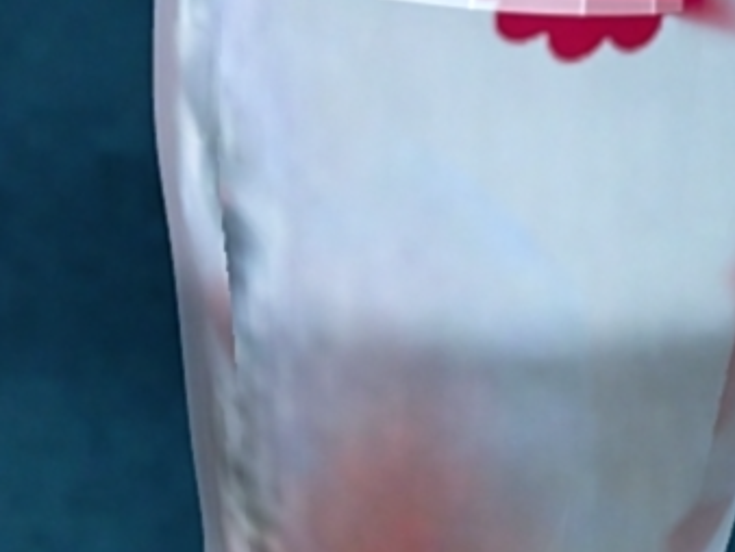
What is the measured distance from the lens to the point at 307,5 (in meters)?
0.121

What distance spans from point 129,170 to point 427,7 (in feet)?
0.277

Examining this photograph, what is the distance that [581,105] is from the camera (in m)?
0.119

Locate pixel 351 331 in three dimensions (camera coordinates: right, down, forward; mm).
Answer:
(-1, 5, 131)

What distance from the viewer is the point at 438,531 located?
139 millimetres

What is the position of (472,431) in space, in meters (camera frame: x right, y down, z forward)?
(0.009, 0.013, 0.133)

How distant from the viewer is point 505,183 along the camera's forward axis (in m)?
0.121

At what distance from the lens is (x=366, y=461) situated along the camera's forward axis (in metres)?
0.137

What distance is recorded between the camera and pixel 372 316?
0.130 metres

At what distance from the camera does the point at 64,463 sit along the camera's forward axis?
0.211 meters

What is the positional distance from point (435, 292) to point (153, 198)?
7.7 centimetres

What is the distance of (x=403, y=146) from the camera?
0.122 meters

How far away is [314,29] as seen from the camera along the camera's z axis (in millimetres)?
121

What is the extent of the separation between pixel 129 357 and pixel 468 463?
8.1 centimetres

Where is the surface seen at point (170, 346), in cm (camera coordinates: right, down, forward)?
(-2.6, 0.9, 20.3)
